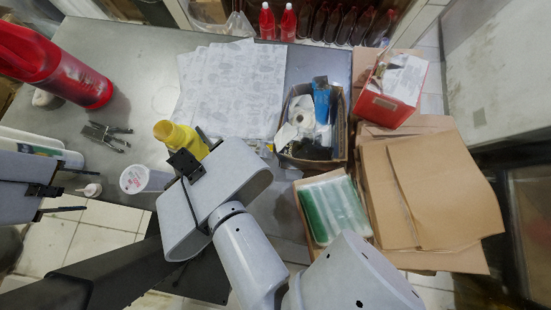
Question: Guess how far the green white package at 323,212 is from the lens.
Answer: roughly 34.2 centimetres

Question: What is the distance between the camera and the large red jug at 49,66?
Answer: roughly 43.5 centimetres

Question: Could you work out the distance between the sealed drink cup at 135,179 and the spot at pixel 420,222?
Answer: roughly 66.8 centimetres

